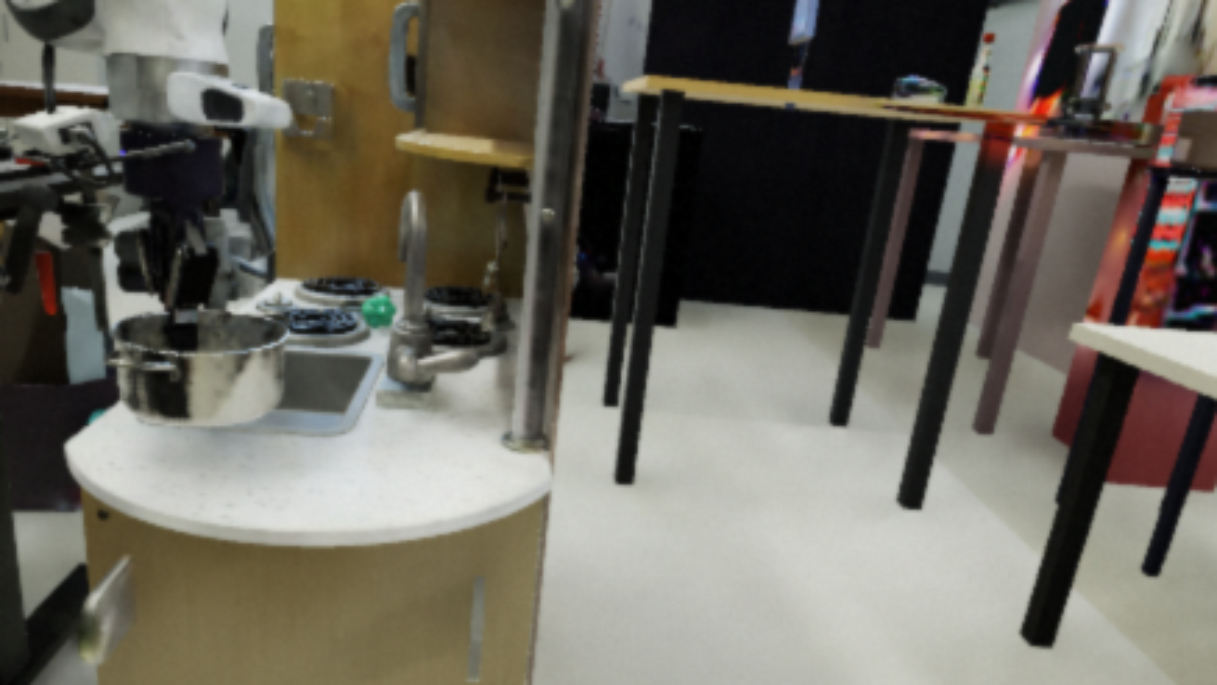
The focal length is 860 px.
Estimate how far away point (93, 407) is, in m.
1.679
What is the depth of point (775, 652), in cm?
147.5
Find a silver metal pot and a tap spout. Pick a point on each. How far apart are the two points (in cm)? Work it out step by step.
Silver metal pot: pixel (235, 368), depth ≈ 63.0 cm
Tap spout: pixel (410, 252), depth ≈ 81.0 cm
Gap in the image plane ≈ 15.0 cm
Depth gap = 81.0 − 63.0 = 18.0 cm
Distance = √(gap in the image plane² + depth gap²) = √(15.0² + 18.0²) = 23.4 cm
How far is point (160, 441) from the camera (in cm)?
69.7
